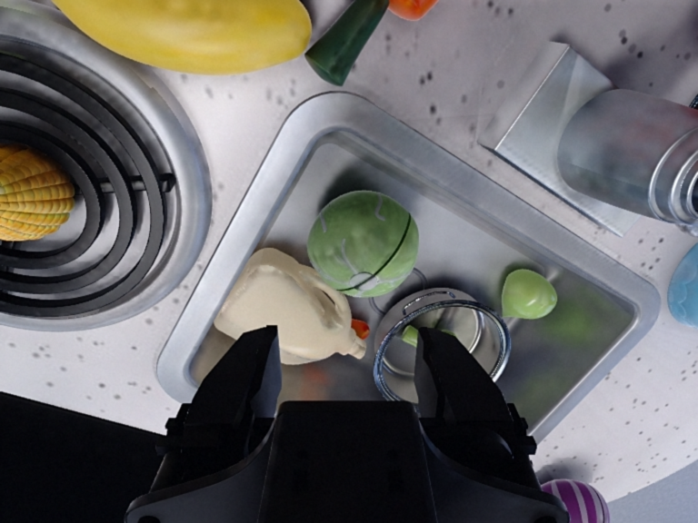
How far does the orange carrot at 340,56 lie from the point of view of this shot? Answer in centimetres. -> 16cm
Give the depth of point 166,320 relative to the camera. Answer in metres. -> 0.23m
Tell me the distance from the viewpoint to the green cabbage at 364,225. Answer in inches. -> 9in
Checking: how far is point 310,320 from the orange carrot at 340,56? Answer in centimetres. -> 16cm
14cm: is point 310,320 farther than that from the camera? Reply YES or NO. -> YES
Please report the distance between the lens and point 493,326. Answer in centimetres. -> 32cm
